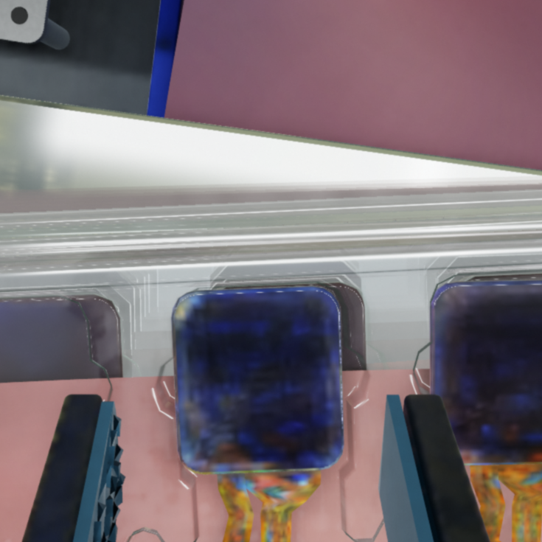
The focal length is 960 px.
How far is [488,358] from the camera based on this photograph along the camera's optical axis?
0.645 ft

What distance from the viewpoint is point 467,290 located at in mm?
195

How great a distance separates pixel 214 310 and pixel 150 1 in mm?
836

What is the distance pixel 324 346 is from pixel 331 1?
0.472 m

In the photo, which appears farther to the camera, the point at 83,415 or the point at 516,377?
the point at 516,377

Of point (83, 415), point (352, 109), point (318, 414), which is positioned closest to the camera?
point (83, 415)

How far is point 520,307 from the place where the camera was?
0.641ft

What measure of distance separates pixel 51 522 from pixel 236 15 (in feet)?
1.745

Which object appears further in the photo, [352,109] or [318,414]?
[352,109]

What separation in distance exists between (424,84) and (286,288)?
18.48 inches

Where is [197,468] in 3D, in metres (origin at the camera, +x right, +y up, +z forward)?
(-0.015, -0.041, 0.198)

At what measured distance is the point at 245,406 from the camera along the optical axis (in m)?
0.196

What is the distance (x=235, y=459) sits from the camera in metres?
0.198

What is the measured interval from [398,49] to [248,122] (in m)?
0.110

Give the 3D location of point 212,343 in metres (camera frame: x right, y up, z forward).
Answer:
(-0.012, -0.015, 0.194)

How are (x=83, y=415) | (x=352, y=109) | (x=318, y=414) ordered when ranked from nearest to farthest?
1. (x=83, y=415)
2. (x=318, y=414)
3. (x=352, y=109)

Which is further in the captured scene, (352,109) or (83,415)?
(352,109)

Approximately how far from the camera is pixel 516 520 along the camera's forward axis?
0.202 m

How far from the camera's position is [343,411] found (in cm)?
19.8

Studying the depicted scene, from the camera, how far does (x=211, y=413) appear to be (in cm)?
19.6

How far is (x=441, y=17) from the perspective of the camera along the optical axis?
0.630m

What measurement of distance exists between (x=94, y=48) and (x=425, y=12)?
17.81 inches

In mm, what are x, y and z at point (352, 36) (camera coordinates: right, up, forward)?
(54, 155, 628)
